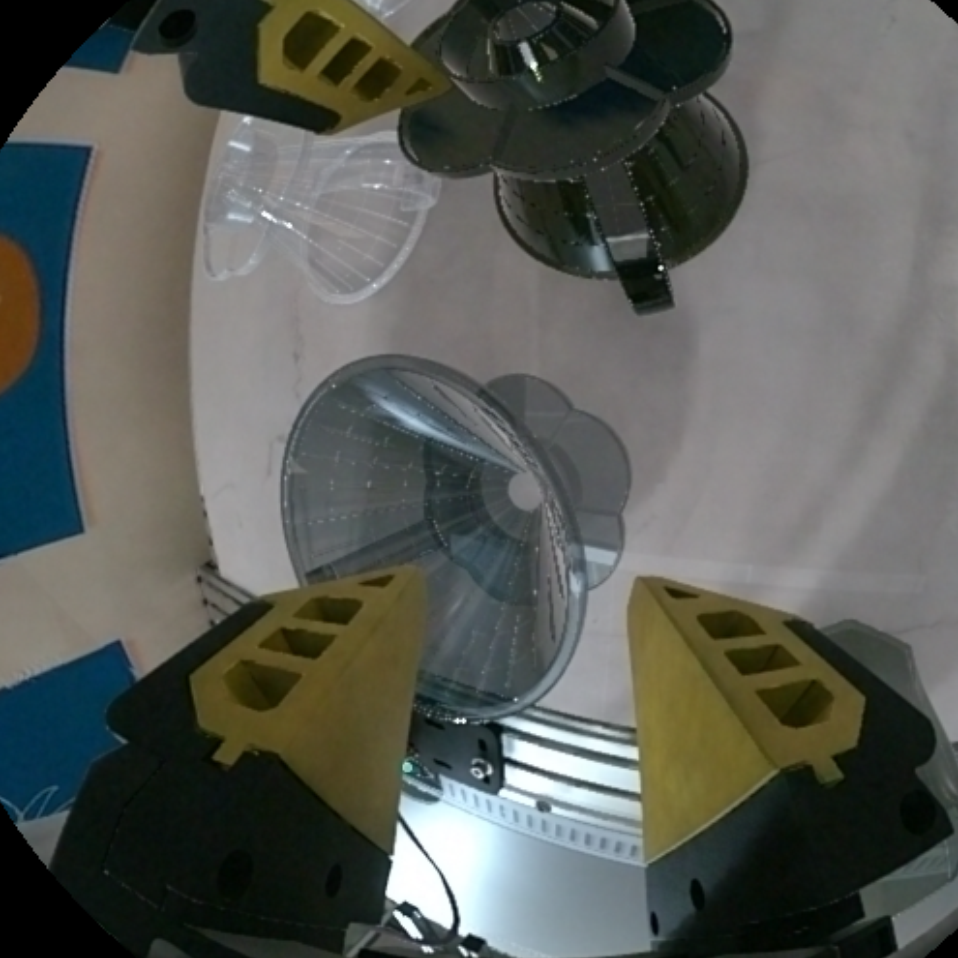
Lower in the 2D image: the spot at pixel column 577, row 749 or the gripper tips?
The spot at pixel column 577, row 749.
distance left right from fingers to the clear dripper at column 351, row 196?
Left by 8.3 cm.
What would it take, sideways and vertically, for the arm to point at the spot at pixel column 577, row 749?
Right by 2.7 cm, down by 17.2 cm.
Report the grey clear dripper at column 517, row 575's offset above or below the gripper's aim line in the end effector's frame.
Down by 3.5 cm.
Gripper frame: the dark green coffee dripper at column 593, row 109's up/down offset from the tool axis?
Up by 10.7 cm.
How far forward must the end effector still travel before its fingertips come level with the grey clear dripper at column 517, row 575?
4.1 cm.
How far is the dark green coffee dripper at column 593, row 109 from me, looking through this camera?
7.2 cm.
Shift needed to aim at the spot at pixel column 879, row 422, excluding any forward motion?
Right by 12.6 cm, up by 2.8 cm.
